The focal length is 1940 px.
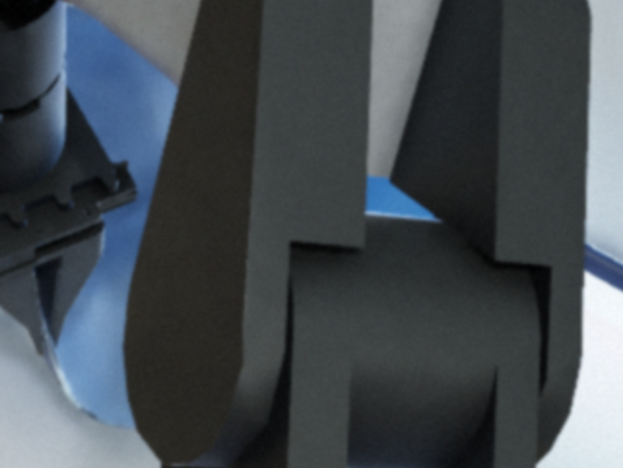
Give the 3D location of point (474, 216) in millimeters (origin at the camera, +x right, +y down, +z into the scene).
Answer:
(38, -4, 457)

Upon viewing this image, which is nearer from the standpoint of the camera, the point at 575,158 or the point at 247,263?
the point at 247,263

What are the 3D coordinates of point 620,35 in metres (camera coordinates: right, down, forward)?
(0.165, -0.106, 1.061)

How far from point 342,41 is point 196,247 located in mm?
56

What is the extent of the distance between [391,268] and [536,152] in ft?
0.153

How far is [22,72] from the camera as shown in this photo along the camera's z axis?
692 millimetres

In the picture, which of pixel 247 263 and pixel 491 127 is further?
pixel 491 127

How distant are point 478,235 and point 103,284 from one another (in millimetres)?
508

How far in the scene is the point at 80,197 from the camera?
0.764 m

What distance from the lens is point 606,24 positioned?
1061 mm

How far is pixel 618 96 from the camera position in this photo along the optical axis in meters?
1.076

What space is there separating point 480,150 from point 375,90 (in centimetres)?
3.5

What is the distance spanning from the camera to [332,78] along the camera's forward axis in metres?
0.430

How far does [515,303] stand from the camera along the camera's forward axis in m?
0.453

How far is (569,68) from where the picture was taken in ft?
1.521

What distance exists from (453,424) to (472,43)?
90 millimetres

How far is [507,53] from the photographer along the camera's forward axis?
45.5 centimetres

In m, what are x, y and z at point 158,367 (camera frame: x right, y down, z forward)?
(-0.036, 0.031, 0.450)

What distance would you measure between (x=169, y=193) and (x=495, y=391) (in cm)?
8.8

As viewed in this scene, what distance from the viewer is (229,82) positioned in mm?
431
